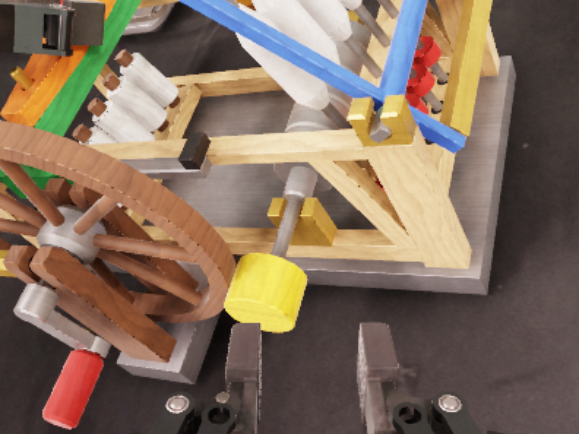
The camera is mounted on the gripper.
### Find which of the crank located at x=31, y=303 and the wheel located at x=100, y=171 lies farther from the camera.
The crank.

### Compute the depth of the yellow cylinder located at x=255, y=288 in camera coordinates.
Around 25.5 centimeters.

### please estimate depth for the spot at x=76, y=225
Around 26.4 centimeters.

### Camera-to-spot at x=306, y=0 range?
Around 24.8 centimeters.

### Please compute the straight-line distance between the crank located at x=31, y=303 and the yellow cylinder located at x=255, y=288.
Around 8.3 centimeters.

